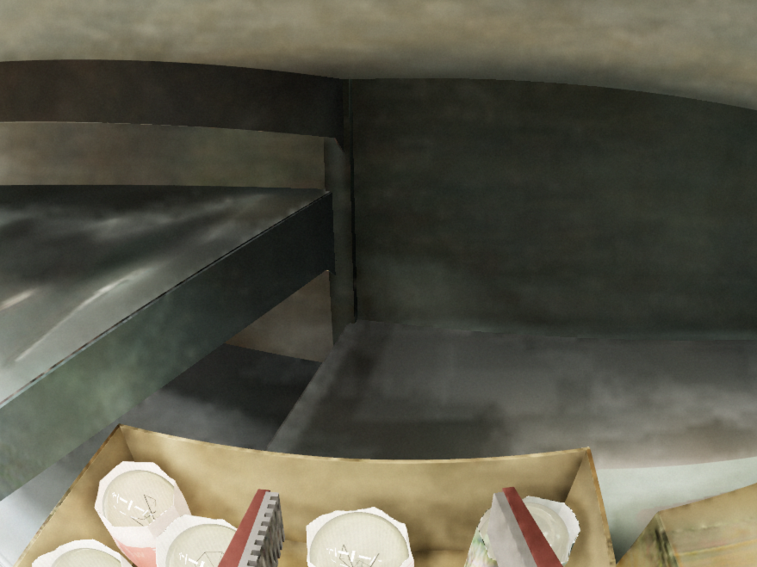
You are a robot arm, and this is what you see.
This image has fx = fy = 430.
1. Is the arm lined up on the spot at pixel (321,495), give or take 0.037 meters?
no
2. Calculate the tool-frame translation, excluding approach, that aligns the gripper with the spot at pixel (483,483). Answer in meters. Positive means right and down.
(0.056, 0.054)
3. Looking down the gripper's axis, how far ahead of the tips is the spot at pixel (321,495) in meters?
0.096
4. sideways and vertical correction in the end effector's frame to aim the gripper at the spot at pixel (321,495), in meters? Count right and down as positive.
(-0.034, 0.068)
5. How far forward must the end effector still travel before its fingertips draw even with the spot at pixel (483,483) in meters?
0.086
